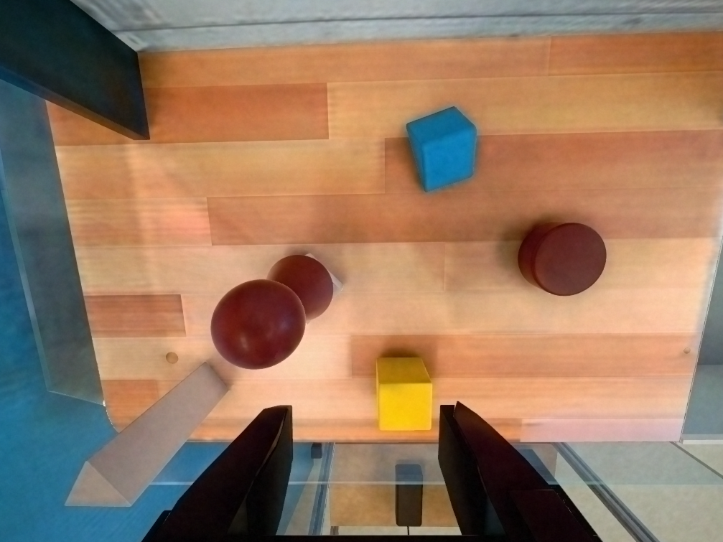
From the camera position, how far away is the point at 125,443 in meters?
0.109

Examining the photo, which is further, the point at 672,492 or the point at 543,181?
the point at 672,492

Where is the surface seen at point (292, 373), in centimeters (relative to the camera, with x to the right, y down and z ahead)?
(-4.6, 6.9, 17.0)

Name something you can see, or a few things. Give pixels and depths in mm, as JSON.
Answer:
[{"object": "tall beige block", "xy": [103, 472], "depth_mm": 99}, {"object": "blue block", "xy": [437, 134], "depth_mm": 130}, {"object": "dark red pawn", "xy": [252, 334], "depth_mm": 75}, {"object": "yellow block", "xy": [414, 402], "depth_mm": 139}]

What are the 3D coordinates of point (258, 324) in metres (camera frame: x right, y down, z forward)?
(-0.031, 0.016, 0.076)

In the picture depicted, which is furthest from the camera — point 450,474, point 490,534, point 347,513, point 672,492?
point 672,492

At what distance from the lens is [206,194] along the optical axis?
0.499 ft

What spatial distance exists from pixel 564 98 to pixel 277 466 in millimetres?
216

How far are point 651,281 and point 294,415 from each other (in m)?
0.244

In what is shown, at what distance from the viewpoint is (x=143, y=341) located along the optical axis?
168 millimetres

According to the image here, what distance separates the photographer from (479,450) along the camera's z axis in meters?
0.068

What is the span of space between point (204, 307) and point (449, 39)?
0.695 feet

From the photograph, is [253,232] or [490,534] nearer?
[490,534]

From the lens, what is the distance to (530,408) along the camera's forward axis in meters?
0.171

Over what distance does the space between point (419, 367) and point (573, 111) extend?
16.9 centimetres

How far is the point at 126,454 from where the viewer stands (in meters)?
0.108

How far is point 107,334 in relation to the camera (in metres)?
0.168

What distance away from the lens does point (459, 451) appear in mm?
71
